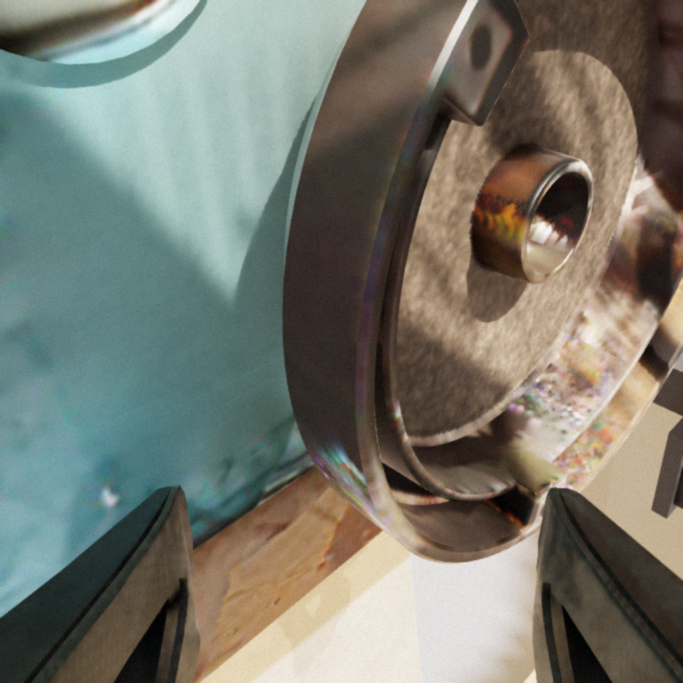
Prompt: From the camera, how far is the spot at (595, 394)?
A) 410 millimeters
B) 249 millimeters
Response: B)

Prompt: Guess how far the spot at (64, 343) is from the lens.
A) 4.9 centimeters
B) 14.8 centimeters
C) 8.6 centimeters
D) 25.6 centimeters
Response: B)

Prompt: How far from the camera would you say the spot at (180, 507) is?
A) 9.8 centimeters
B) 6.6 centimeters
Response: A)

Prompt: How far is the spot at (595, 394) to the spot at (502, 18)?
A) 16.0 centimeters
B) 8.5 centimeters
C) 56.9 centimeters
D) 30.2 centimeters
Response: A)

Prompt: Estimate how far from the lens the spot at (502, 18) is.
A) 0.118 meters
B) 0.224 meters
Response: A)

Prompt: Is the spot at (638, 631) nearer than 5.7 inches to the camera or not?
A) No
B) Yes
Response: B)

